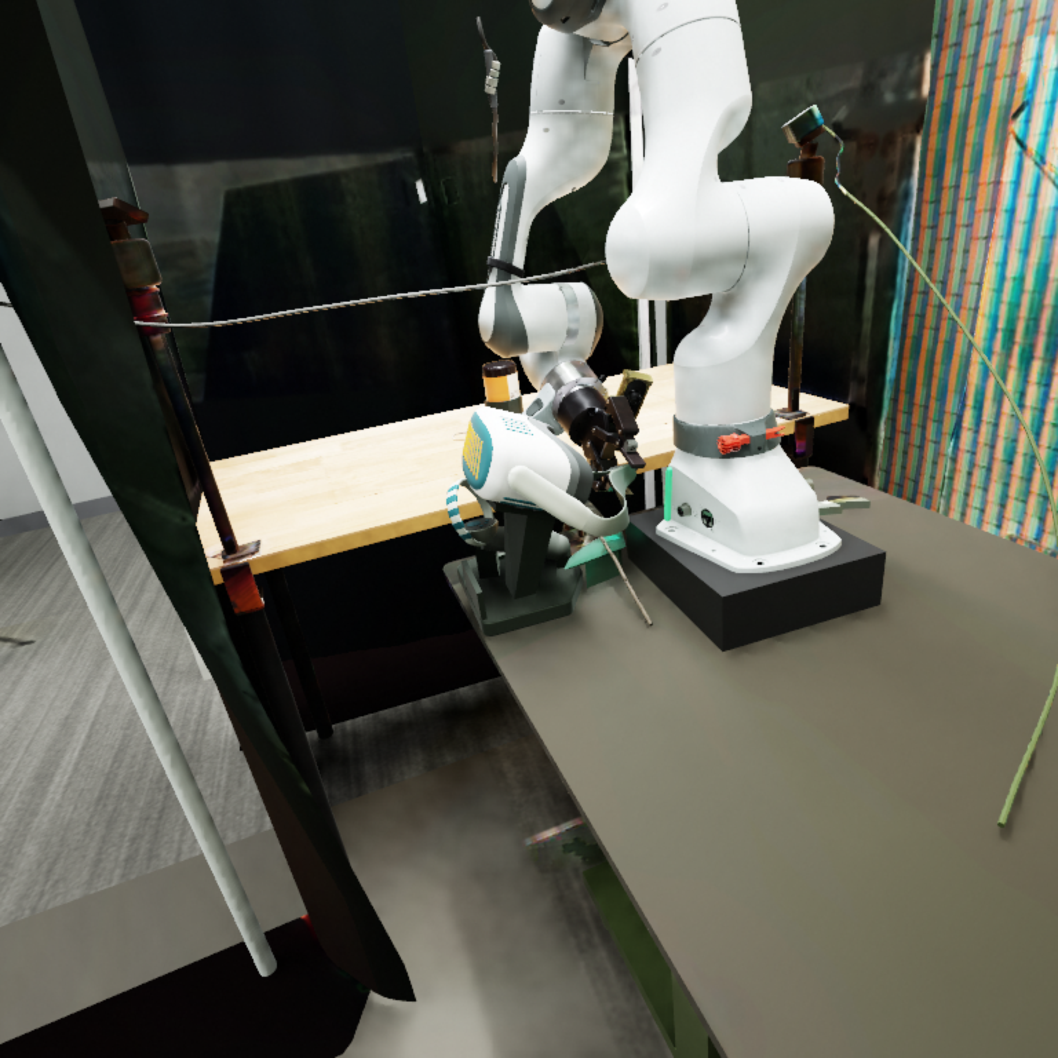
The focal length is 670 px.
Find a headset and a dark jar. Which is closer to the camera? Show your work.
Headset: pixel (500, 447), depth: about 71.6 cm
Dark jar: pixel (500, 382), depth: about 137.6 cm
Depths: 71.6 < 137.6
Closer: headset
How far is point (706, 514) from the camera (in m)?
0.788
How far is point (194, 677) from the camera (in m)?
2.099
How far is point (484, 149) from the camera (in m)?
1.640
